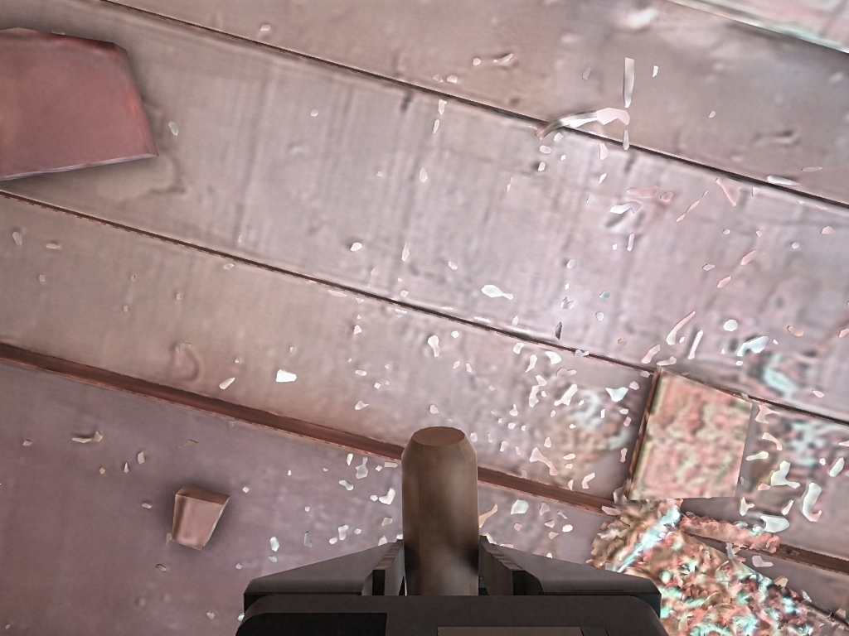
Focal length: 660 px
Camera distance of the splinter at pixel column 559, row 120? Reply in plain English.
27.1 centimeters, roughly.

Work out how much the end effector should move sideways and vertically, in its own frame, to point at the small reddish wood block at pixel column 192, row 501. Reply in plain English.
To line the gripper up with the small reddish wood block at pixel column 192, row 501 in its own frame, it should move 10.3 centimeters left and 2.1 centimeters down.

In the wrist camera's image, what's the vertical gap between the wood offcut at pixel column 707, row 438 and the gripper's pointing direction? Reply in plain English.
Go 0.5 centimeters up.

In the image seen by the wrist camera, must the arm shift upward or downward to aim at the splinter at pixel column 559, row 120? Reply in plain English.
Shift up.

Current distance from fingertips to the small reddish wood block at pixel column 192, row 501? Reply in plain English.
The small reddish wood block at pixel column 192, row 501 is 13.8 centimeters away.

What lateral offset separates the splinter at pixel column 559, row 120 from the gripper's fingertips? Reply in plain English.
It's 5.0 centimeters right.

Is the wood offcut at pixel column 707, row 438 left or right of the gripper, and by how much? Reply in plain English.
Looks like 11.7 centimeters right.

